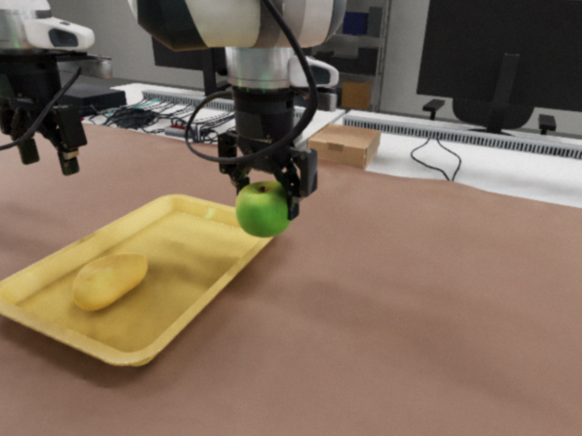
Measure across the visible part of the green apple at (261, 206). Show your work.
Physical size ≈ 8.0 cm
Edges: (258, 182), (265, 237)
Size in the image = √((265 − 258)² + (237 − 182)²) = 55 px
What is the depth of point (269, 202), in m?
0.474
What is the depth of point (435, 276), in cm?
58.4
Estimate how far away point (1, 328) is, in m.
0.445
